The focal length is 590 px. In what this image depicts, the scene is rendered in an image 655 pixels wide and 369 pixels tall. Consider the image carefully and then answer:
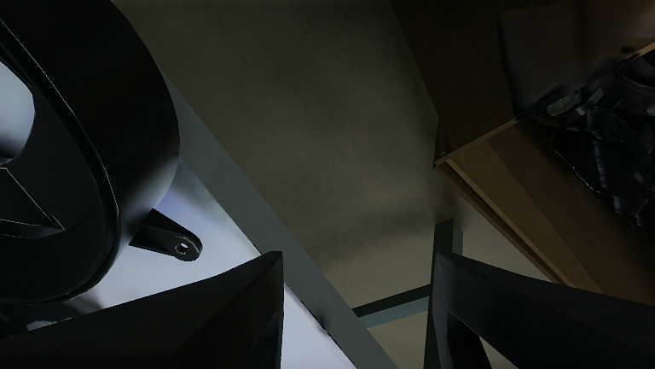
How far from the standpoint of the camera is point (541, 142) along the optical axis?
2.857ft

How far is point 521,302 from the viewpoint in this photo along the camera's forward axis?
7.4cm

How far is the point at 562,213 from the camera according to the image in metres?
0.76

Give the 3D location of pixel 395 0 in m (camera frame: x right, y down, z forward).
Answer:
(0.072, -0.196, 0.627)

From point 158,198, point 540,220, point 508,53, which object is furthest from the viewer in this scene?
point 540,220

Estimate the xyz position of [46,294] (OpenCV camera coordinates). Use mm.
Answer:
(-94, 37, 198)

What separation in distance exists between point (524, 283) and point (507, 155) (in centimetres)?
67.9

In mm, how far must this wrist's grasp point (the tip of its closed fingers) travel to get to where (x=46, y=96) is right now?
93

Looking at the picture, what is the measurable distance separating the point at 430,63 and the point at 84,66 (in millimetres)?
467

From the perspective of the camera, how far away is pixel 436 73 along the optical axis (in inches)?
22.92

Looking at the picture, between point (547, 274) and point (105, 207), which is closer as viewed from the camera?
point (105, 207)

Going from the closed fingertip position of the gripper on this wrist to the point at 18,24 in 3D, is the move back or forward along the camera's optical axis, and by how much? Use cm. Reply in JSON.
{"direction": "forward", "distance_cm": 2.3}

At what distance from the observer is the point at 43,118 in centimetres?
19.5

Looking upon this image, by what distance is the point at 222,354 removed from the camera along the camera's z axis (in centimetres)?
6.5

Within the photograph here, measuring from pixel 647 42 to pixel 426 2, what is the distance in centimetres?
21.6

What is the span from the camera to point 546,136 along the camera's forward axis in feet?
2.97

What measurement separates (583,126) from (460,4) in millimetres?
305

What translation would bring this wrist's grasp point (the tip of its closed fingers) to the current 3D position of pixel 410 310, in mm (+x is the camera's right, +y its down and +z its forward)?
(139, 200, 905)

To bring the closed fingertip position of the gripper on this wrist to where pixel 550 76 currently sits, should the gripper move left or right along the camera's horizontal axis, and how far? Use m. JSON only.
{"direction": "right", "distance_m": 0.188}

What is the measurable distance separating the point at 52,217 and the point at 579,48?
44.9cm

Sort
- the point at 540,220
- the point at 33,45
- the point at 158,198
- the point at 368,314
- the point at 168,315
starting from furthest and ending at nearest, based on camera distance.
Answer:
the point at 368,314 > the point at 540,220 > the point at 158,198 > the point at 33,45 > the point at 168,315

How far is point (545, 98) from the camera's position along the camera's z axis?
51.4cm

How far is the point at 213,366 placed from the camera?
61mm

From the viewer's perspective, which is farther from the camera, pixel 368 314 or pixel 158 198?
pixel 368 314

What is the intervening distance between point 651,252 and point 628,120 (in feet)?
0.95

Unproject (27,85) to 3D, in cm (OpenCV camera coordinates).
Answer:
(-9.6, -3.2, 18.8)
